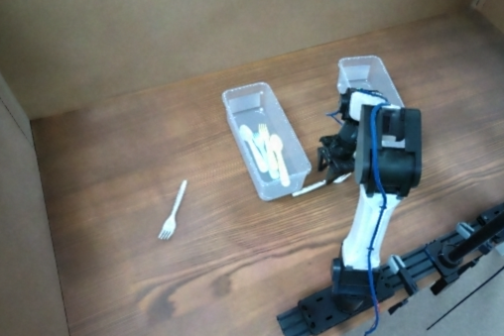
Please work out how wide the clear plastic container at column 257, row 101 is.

148 mm

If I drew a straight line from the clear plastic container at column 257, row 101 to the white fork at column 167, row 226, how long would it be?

425 mm

